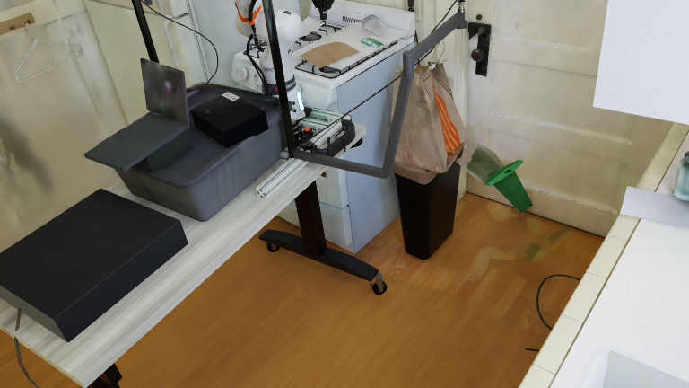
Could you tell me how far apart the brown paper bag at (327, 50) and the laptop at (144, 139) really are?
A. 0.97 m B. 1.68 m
A
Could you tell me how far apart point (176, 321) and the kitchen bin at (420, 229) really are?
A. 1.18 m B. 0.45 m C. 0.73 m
A
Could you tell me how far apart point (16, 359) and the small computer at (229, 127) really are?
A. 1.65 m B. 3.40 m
A
